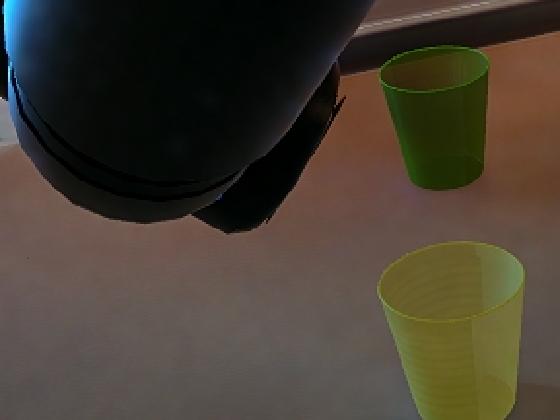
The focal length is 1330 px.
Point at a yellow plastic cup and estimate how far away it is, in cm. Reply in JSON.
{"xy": [471, 335], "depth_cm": 66.7}
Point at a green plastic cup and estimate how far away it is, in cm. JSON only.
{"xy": [442, 78], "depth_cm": 95.7}
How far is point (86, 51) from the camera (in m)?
0.311
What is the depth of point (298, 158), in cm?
43.9
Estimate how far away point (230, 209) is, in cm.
44.8
